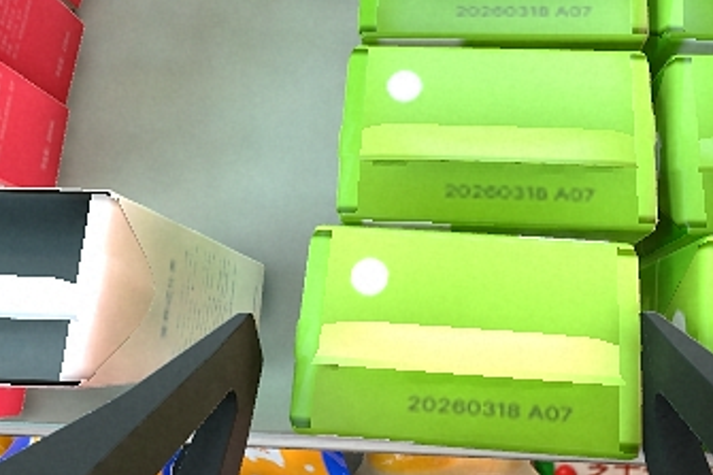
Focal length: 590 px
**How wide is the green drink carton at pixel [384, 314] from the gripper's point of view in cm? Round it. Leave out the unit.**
4

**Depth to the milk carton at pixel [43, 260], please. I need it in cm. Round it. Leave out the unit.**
12

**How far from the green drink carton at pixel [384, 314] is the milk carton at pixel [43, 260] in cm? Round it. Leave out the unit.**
7

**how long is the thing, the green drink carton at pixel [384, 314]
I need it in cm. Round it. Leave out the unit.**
6

